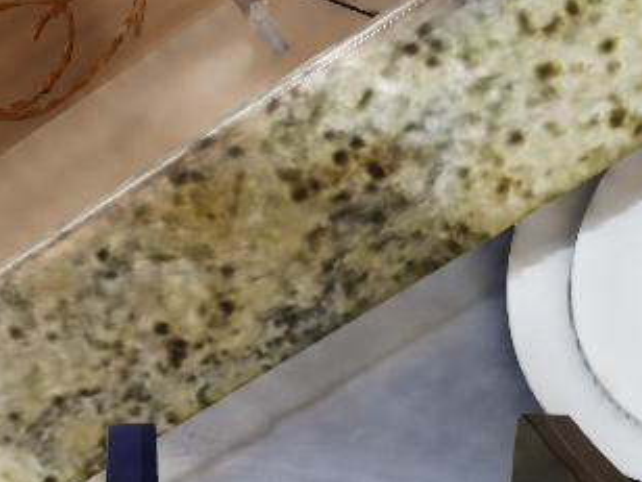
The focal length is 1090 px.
pixel [388, 53] in-plane fingertip correction (mm) ... right by 66 / up by 48
pixel [388, 53] along-axis offset from fingertips (mm) ... 255
